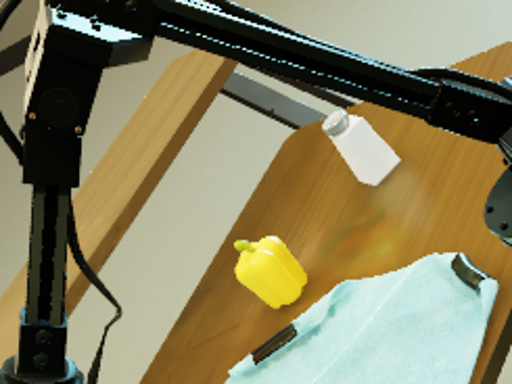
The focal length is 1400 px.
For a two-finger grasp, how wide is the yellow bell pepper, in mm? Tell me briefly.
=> About 47 millimetres, judging by the image.
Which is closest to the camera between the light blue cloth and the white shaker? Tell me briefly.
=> The light blue cloth, I think.
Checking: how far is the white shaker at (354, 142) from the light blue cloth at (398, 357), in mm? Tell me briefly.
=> ~301 millimetres
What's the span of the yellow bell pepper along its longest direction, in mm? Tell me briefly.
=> Best guess, 67 millimetres.
